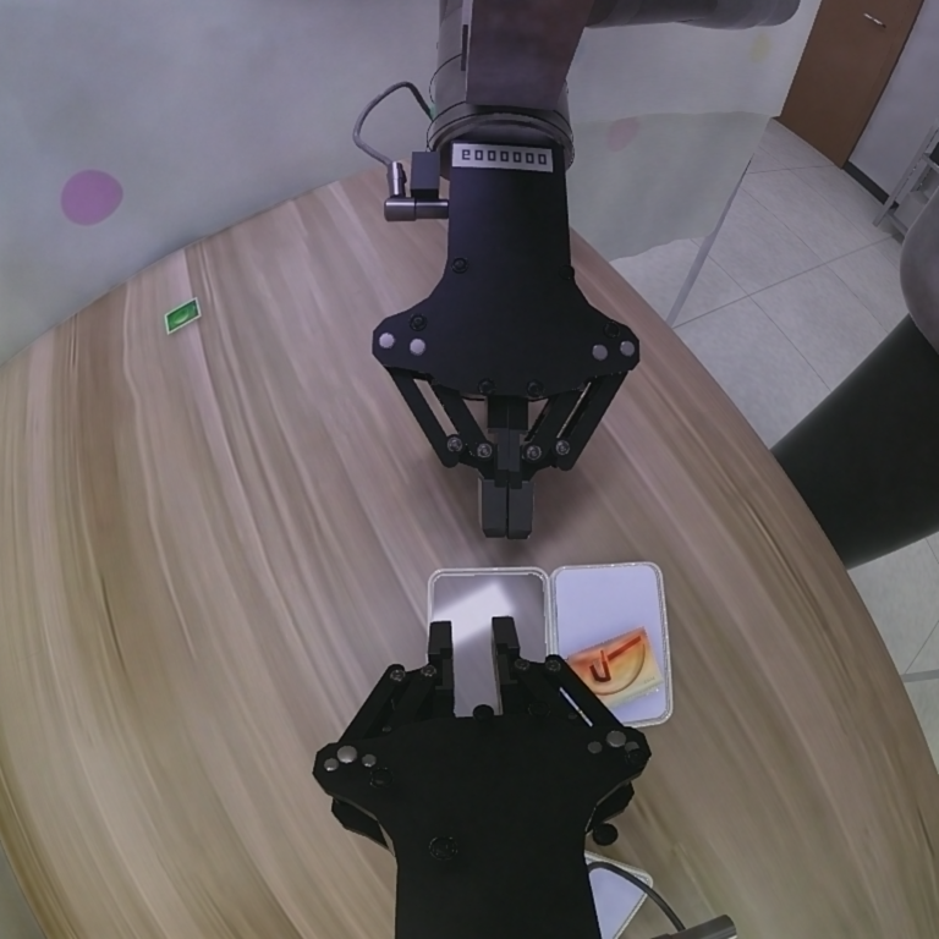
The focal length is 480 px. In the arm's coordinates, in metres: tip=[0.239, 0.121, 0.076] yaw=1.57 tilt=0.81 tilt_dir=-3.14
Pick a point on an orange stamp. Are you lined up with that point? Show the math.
Orange stamp: at (621, 658)
Going straight down, the gripper lands at: (470, 636)
Offset right in the image ≈ 0.069 m
Offset up in the image ≈ -0.018 m
Image right, in the arm's axes = (cos(yaw), sin(yaw)) = (cos(1.57), sin(1.57)) = (0.001, 1.000)
Image up, in the arm's axes = (-sin(yaw), cos(yaw)) = (-1.000, 0.001)
Move = offset right × image right + offset up × image up = 0.069 × (0.001, 1.000) + (-0.018) × (-1.000, 0.001) = (0.018, 0.069) m
Goal = tip + move = (0.239, 0.121) + (0.018, 0.069) = (0.257, 0.190) m
Distance to move = √(0.018² + 0.069²) = 0.071 m
Lined up (within 0.02 m)? 0.071 ≥ 0.02, so no
